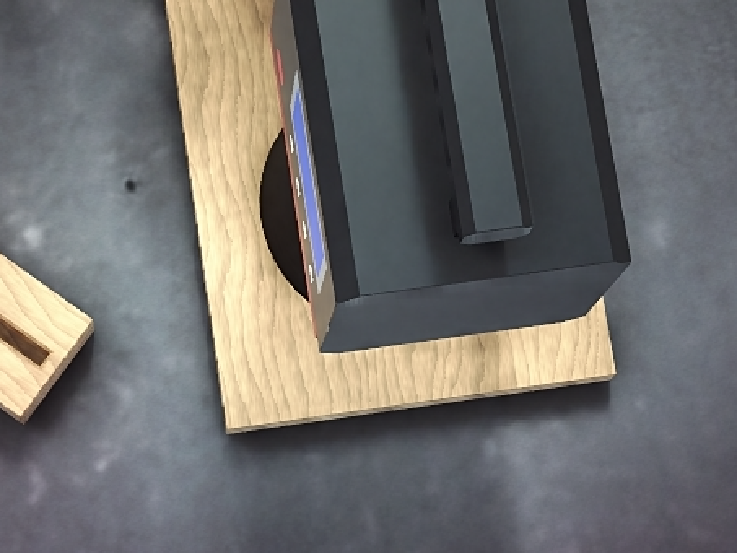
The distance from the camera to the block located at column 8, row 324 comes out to 84.5 cm.
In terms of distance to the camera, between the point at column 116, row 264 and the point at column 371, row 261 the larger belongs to the point at column 116, row 264.
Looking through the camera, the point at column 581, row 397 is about 87.2 cm away.
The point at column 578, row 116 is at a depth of 68.4 cm.
